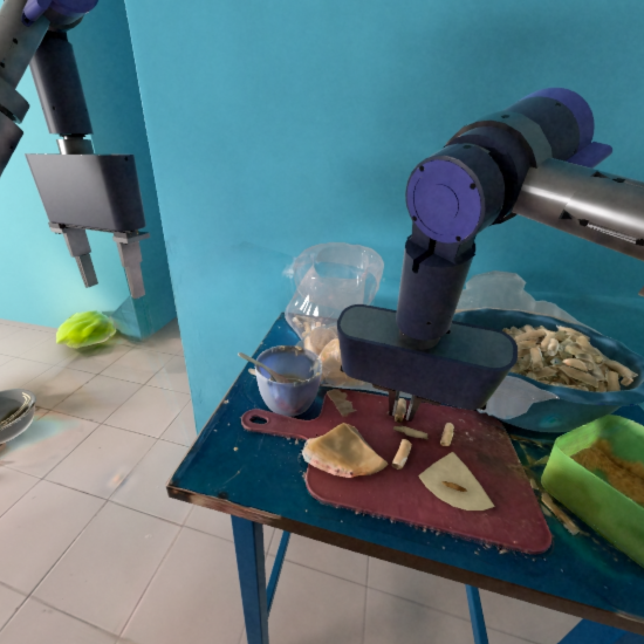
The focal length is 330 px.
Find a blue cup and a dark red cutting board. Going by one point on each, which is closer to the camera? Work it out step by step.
Blue cup: pixel (305, 371), depth ≈ 50.9 cm
Dark red cutting board: pixel (513, 512), depth ≈ 33.8 cm
Compare the depths: 33.8 < 50.9
Answer: dark red cutting board
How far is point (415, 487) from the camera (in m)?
0.364
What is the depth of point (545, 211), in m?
0.186
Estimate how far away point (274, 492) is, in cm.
36.6
